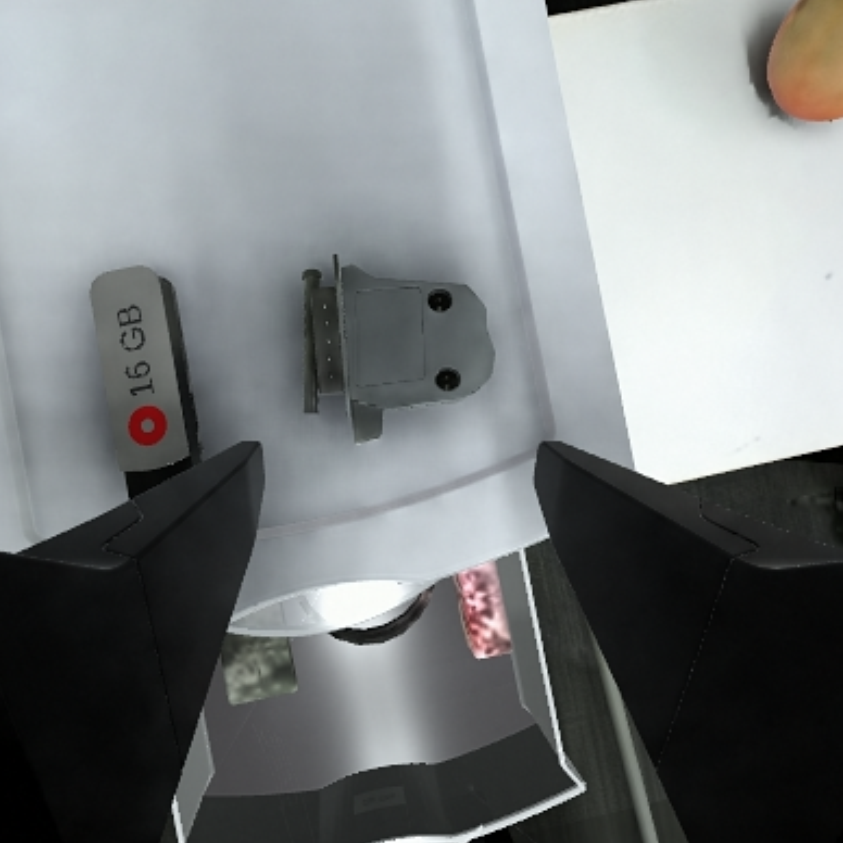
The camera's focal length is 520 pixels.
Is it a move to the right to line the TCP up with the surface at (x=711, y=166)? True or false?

True.

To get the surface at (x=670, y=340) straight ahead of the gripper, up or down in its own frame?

Down.

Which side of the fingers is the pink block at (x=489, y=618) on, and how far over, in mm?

Right by 47 mm.

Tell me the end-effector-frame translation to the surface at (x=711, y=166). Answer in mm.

Right by 208 mm, up by 67 mm, forward by 257 mm.

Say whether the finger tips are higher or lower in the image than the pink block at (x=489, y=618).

Higher.

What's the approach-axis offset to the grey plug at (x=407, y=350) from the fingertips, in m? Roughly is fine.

0.02 m.

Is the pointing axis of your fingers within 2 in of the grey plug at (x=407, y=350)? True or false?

True.

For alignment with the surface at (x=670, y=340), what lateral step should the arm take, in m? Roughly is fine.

Right by 0.18 m.

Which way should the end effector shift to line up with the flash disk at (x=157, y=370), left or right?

Left.

